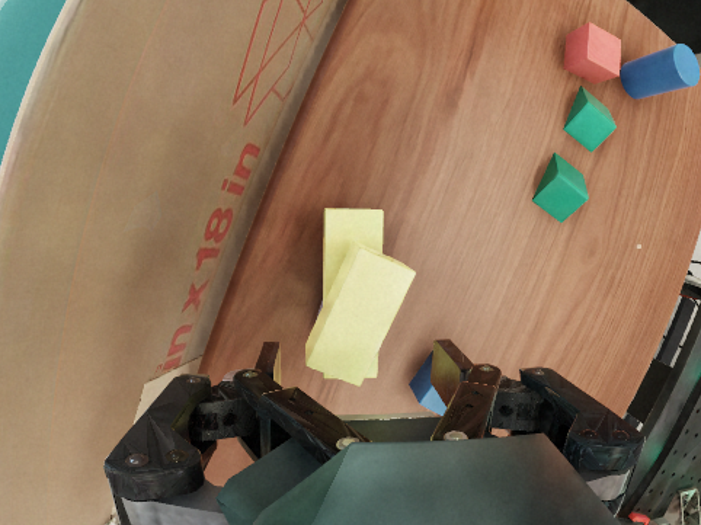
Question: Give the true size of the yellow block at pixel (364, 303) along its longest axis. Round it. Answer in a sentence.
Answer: Based on the photo, the length of the yellow block at pixel (364, 303) is estimated at 6 centimetres.

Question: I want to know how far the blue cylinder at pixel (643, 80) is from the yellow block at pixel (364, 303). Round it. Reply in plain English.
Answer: Straight-line distance, the blue cylinder at pixel (643, 80) to the yellow block at pixel (364, 303): 26 centimetres.

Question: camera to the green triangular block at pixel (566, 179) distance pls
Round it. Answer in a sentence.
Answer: The distance between the camera and the green triangular block at pixel (566, 179) comes out to 23 centimetres.

